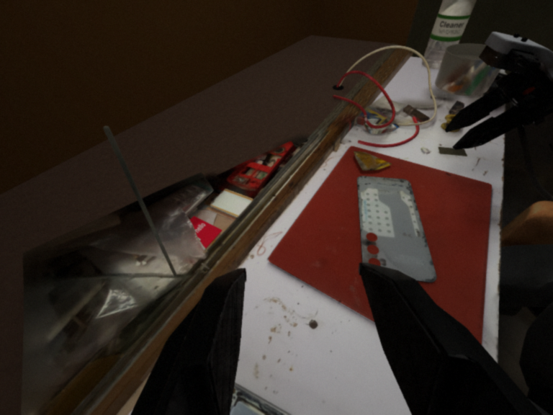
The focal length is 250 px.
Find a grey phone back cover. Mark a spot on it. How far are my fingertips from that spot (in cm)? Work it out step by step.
Where the fingertips would meet: pixel (306, 261), depth ~ 10.5 cm
Grey phone back cover: pixel (395, 206), depth ~ 32.1 cm
Forward = object depth - fingertip depth = 32.1 - 10.5 = 21.6 cm
Right of the fingertips ~ 14.3 cm
Down from the fingertips ~ -2.4 cm
Total distance = sqrt(forward**2 + right**2 + down**2) = sqrt(21.6**2 + 14.3**2 + (-2.4)**2) = 26.0 cm
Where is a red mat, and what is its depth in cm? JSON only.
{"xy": [327, 253], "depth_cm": 27.9}
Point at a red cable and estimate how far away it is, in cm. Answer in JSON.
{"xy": [366, 143], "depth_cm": 42.3}
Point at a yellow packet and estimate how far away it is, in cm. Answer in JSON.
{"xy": [371, 164], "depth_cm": 37.4}
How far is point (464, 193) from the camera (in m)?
0.333
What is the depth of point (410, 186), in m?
0.343
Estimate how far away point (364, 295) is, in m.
0.244
